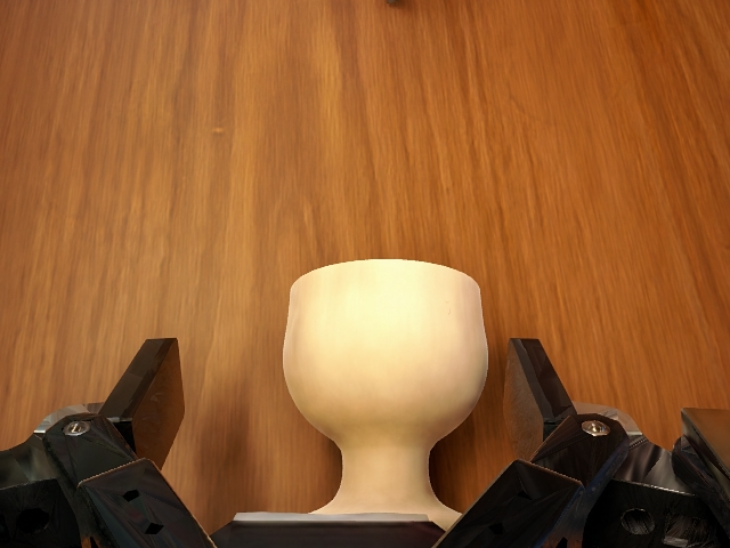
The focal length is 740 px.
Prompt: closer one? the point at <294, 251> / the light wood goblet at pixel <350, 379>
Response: The light wood goblet at pixel <350, 379>

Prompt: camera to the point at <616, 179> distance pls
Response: 22.3 cm

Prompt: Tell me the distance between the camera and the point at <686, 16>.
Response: 25.0 cm

